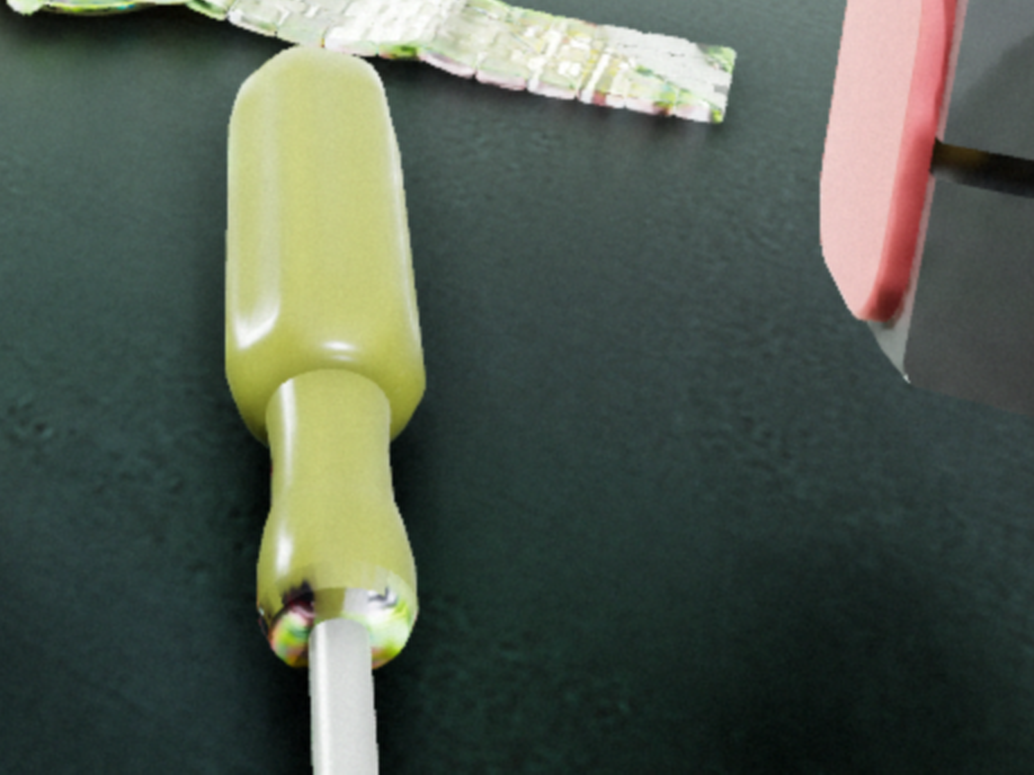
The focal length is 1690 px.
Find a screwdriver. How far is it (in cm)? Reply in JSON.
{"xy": [350, 303], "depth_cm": 17.9}
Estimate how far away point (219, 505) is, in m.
0.186
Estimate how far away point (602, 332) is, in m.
0.211
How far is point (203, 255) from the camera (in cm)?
21.9
